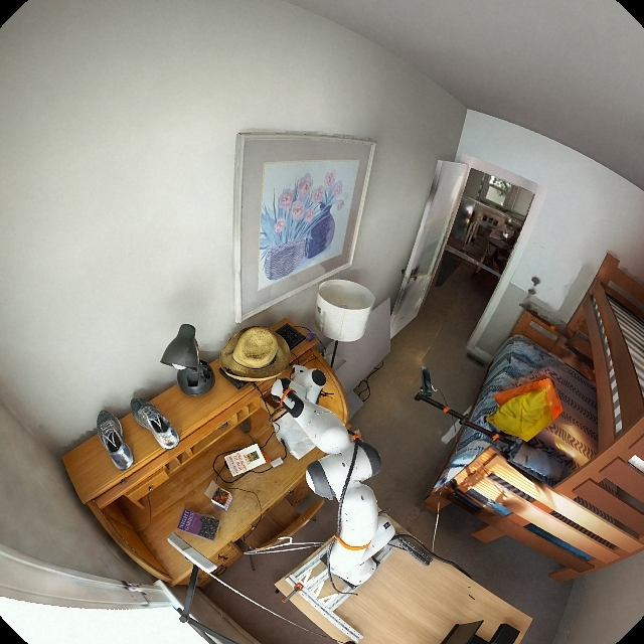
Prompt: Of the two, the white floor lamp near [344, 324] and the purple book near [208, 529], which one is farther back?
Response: white floor lamp

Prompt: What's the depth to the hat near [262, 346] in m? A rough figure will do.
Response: 1.24

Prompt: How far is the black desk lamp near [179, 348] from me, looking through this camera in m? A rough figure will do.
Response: 0.80

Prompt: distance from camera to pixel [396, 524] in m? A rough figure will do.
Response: 1.17

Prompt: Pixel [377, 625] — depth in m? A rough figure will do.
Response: 0.77

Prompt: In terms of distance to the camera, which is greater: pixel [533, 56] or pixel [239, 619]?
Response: pixel [239, 619]

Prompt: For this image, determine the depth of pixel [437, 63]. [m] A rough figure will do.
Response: 1.09

